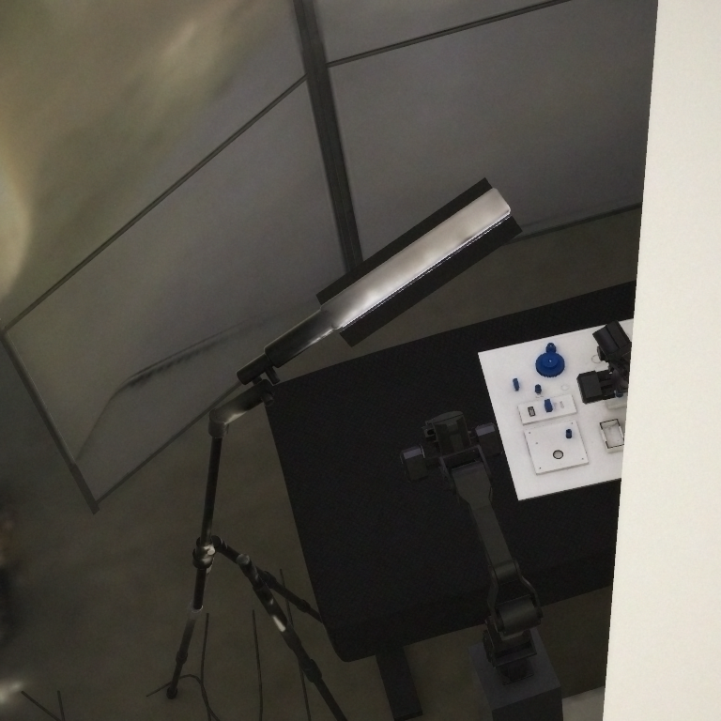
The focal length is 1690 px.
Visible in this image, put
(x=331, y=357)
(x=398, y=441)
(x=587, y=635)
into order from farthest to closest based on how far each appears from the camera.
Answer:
(x=331, y=357), (x=587, y=635), (x=398, y=441)

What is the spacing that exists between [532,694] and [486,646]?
0.140 metres

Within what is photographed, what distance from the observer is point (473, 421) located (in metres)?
3.574

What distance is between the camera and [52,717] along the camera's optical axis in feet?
13.517

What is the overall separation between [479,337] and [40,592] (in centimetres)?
140.8

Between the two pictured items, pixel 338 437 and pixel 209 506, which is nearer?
pixel 209 506

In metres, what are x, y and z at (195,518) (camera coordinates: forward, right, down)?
(4.399, -0.430, 0.412)

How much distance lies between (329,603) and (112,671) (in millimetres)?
1018

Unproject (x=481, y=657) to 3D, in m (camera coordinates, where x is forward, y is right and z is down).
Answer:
(3.258, 0.233, 0.574)

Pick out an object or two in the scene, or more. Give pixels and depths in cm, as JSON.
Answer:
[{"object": "large blue gear", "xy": [542, 366], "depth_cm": 361.3}, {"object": "light stand", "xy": [395, 258], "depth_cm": 288.6}]

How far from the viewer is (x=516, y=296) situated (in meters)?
4.689

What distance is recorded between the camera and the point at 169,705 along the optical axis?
13.449 ft

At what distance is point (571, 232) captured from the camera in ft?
15.736

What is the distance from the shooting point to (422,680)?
159.59 inches

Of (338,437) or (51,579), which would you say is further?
(51,579)

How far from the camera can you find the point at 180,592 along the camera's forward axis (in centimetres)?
427.7

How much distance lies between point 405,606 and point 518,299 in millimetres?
1533

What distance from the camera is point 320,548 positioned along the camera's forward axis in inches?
135.46
